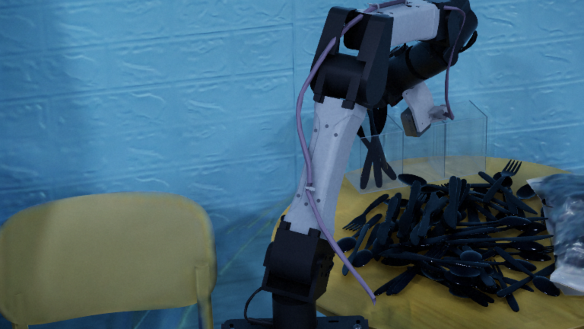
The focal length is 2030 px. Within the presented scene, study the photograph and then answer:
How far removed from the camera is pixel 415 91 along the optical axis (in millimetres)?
3147

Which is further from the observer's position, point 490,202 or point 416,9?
point 490,202

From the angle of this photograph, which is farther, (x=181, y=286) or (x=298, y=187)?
(x=181, y=286)

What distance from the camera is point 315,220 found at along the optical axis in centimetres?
280.3

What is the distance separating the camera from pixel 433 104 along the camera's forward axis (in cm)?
317.0

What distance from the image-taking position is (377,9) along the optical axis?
112.95 inches

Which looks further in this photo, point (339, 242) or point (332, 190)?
point (339, 242)

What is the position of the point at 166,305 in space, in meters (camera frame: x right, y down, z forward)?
(-0.200, 0.223, 3.219)

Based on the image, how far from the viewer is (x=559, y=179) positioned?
3.207m

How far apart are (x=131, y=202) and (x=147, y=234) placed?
5.7cm

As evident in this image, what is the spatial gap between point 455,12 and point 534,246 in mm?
371

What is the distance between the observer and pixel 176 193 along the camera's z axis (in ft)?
10.467

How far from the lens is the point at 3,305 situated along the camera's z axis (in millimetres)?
3131

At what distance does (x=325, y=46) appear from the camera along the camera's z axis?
111.75 inches

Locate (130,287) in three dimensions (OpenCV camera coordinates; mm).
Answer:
(-256, 195, 3220)

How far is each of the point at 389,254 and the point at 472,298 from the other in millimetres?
149

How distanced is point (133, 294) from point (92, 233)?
118 mm
